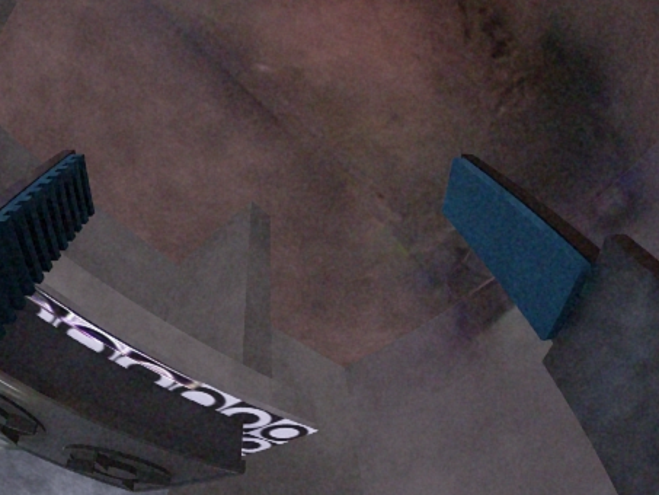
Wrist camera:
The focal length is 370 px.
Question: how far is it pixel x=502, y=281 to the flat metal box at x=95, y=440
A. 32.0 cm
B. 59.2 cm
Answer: B

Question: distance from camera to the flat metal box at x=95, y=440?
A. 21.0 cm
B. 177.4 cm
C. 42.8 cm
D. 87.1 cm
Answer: C

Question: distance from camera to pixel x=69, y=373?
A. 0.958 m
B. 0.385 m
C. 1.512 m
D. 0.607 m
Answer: B

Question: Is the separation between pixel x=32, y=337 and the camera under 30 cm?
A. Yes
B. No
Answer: B

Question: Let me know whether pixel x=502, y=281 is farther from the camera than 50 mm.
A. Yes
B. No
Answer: A

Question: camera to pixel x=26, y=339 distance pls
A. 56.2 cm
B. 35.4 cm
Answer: B

